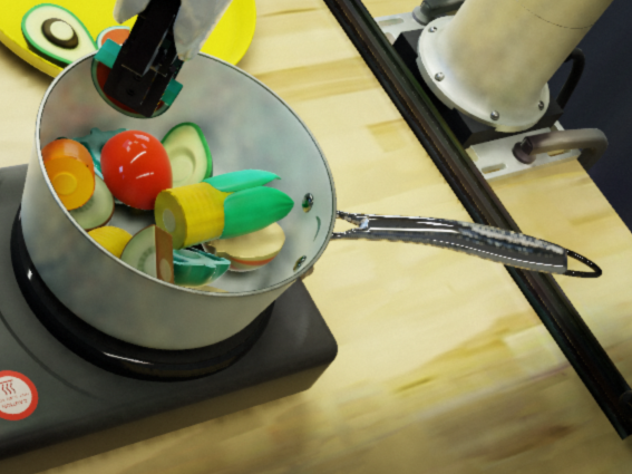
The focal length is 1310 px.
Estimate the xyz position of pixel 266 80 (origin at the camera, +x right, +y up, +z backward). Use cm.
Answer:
(-4.0, 12.7, -106.6)

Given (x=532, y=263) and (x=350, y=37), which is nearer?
(x=532, y=263)

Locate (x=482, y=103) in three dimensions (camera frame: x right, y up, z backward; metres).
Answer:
(0.138, 0.111, -1.100)

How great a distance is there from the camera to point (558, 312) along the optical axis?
1018 mm

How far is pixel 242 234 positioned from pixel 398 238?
0.096 meters

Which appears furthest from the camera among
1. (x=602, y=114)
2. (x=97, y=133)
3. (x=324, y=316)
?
(x=602, y=114)

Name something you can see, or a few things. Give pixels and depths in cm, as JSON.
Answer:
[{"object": "red toy tomato", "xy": [125, 156], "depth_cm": 79.0}]

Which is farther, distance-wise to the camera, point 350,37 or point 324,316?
point 350,37

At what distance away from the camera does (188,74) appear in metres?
0.821

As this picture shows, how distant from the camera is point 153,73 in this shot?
70.8 cm

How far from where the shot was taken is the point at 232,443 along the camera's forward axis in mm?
847

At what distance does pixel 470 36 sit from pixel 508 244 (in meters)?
0.341

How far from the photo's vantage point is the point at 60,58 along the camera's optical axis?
3.098ft

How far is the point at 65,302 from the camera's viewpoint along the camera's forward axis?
0.748 metres

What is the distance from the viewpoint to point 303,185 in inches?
32.13

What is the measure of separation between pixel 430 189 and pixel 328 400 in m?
0.243

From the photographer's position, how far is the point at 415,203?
3.457 feet

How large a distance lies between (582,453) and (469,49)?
33.8cm
